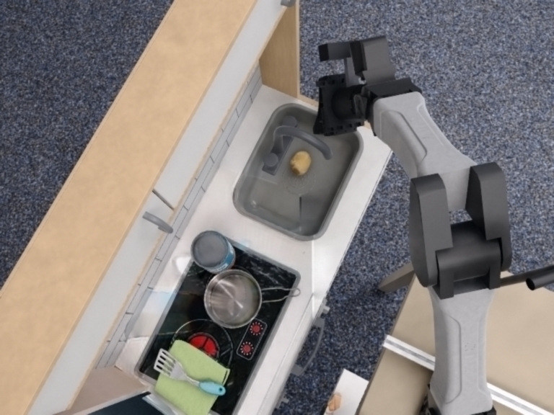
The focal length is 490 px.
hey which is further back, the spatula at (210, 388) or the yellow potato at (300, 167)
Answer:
yellow potato
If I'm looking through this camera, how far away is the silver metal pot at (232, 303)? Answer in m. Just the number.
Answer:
0.861
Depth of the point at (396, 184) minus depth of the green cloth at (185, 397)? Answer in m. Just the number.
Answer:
0.626
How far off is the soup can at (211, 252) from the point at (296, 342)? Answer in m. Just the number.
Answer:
0.217
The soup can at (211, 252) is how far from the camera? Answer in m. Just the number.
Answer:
0.805
